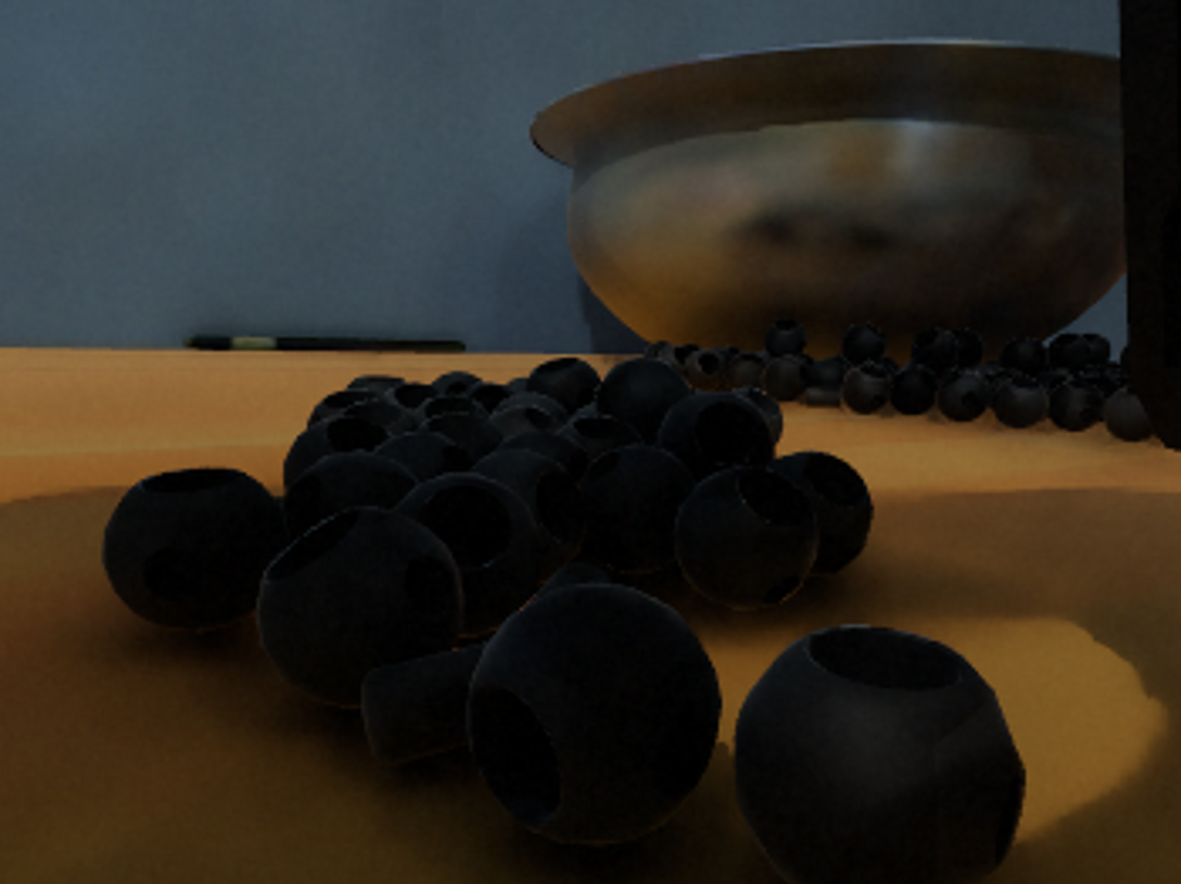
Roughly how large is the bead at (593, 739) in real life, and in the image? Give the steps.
Actual span ≈ 1.7 cm
Endpoints: (593, 583), (593, 846)
Span in the image = 846 - 583 = 263 px
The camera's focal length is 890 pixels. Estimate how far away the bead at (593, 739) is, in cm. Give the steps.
Depth = focal length * actual span / span in the image = 890 * 1.7 / 263 = 5.8 cm
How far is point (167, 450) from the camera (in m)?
0.20
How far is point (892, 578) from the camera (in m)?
0.13
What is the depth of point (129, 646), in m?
0.09
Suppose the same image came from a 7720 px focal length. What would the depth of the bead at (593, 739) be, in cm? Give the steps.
Depth = focal length * actual span / span in the image = 7720 * 1.7 / 263 = 49.9 cm
